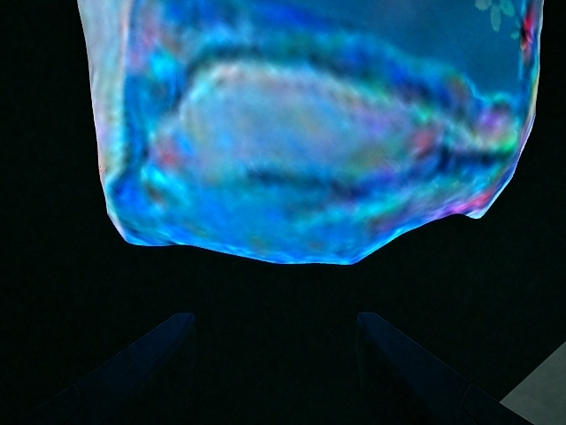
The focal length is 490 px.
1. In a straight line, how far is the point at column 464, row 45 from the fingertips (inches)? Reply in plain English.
roughly 3.3 in
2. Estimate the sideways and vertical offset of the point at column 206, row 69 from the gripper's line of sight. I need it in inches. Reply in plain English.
You'd go 0.7 in to the left and 2.1 in up.
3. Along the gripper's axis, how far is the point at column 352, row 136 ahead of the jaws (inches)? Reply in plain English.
Estimated 1.2 in.
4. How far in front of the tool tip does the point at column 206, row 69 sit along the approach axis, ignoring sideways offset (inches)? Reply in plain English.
1.2 in ahead.
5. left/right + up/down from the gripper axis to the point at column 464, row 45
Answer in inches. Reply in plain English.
The in-plane displacement from the gripper axis to the point at column 464, row 45 amounts to 1.9 in to the right and 2.2 in up.
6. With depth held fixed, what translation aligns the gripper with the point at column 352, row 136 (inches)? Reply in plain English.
Correction is 0.8 in to the right and 1.4 in up.
